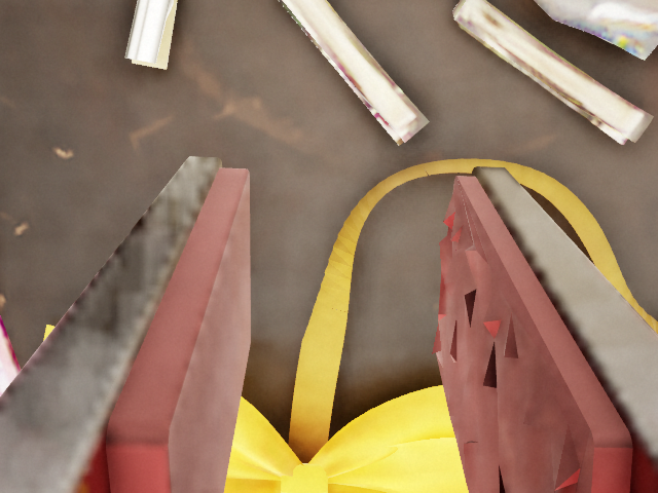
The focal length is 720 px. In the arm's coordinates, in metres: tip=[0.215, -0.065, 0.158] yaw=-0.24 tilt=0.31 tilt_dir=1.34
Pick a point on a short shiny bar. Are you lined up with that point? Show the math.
Short shiny bar: pixel (160, 16)
Spot straight below the gripper: (330, 216)
Gap right in the picture ≈ -0.035 m
Gap up in the picture ≈ 0.039 m
Picture right, in the arm's axes = (cos(yaw), sin(yaw)) = (cos(-0.24), sin(-0.24)) = (0.971, -0.238)
Picture up, in the arm's axes = (-sin(yaw), cos(yaw)) = (0.238, 0.971)
Move = gap right × picture right + gap up × picture up = -0.035 × (0.971, -0.238) + 0.039 × (0.238, 0.971) = (-0.025, 0.046) m
Target = tip + move = (0.215, -0.065) + (-0.025, 0.046) = (0.190, -0.019) m
Distance to move = √((-0.025)² + 0.046²) = 0.052 m
Lined up (within 0.02 m)? 0.052 ≥ 0.02, so no
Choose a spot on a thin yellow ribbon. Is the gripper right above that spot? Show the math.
Thin yellow ribbon: pixel (325, 373)
Spot straight below the gripper: (330, 216)
Gap right in the picture ≈ 0.000 m
Gap up in the picture ≈ -0.033 m
Picture right, in the arm's axes = (cos(yaw), sin(yaw)) = (cos(-0.24), sin(-0.24)) = (0.971, -0.238)
Picture up, in the arm's axes = (-sin(yaw), cos(yaw)) = (0.238, 0.971)
Move = gap right × picture right + gap up × picture up = 0.000 × (0.971, -0.238) + (-0.033) × (0.238, 0.971) = (-0.008, -0.032) m
Target = tip + move = (0.215, -0.065) + (-0.008, -0.032) = (0.207, -0.097) m
Distance to move = √((-0.008)² + (-0.032)²) = 0.033 m
Lined up (within 0.02 m)? 0.033 ≥ 0.02, so no
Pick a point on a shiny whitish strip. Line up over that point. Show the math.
Shiny whitish strip: pixel (487, 20)
Spot straight below the gripper: (330, 216)
Gap right in the picture ≈ 0.030 m
Gap up in the picture ≈ 0.041 m
Picture right, in the arm's axes = (cos(yaw), sin(yaw)) = (cos(-0.24), sin(-0.24)) = (0.971, -0.238)
Picture up, in the arm's axes = (-sin(yaw), cos(yaw)) = (0.238, 0.971)
Move = gap right × picture right + gap up × picture up = 0.030 × (0.971, -0.238) + 0.041 × (0.238, 0.971) = (0.039, 0.033) m
Target = tip + move = (0.215, -0.065) + (0.039, 0.033) = (0.254, -0.032) m
Distance to move = √(0.039² + 0.033²) = 0.051 m
Lined up before the move (within 0.02 m)? 0.051 ≥ 0.02, so no
